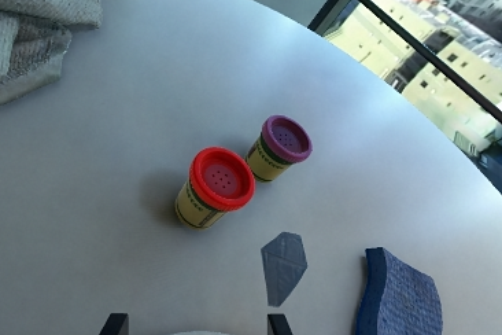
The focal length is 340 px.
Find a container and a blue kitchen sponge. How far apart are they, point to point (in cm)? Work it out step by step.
Container: pixel (206, 213), depth ≈ 25.3 cm
Blue kitchen sponge: pixel (387, 332), depth ≈ 26.8 cm
Difference across the image ≈ 17.3 cm
Depth difference = 26.8 - 25.3 = 1.5 cm
Distance = √(difference across the image² + depth difference²) = √(17.3² + 1.5²) = 17.4 cm
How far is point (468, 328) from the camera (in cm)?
33.8
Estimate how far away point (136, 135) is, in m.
0.311
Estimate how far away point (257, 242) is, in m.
0.294
